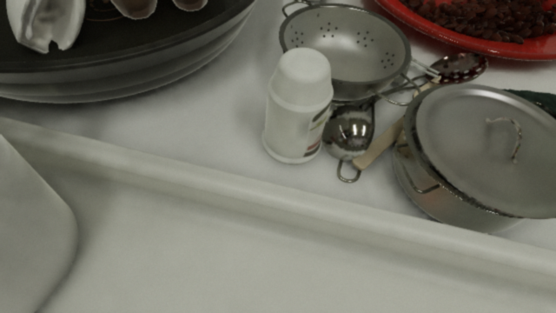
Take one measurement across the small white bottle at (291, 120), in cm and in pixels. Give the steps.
Physical span ≈ 3.6 cm
Opposite edges: (265, 116), (323, 126)
Apparent span = sqrt((323 - 265)^2 + (126 - 116)^2) = 59 px
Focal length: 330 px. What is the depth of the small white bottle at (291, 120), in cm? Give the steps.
Distance = focal length * physical span / apparent span = 330 * 3.6 / 59 = 20.1 cm
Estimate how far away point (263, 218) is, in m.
0.186
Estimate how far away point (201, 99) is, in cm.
25.3
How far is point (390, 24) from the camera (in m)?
0.259
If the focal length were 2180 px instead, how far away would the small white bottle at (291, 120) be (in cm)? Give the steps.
Distance = focal length * physical span / apparent span = 2180 * 3.6 / 59 = 133.0 cm
